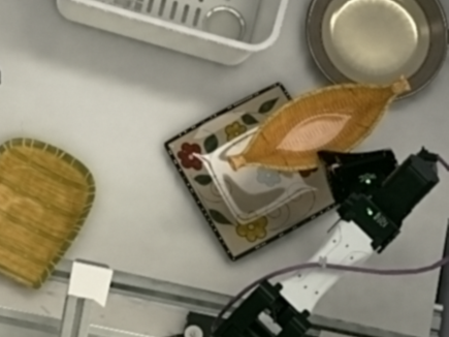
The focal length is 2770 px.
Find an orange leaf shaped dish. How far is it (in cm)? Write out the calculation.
Location: (300, 117)
Edge pixels: (233, 169), (407, 82)
Size in the image = √((407 − 233)² + (169 − 82)²) = 195 px
Actual size ≈ 29.5 cm
Depth = focal length × actual size ÷ size in the image = 2770 × 29.5 ÷ 195 = 419.1 cm
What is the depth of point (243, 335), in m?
3.78
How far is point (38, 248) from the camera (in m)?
4.17
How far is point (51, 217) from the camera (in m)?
4.19
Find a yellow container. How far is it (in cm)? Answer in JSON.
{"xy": [29, 211], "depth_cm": 419.0}
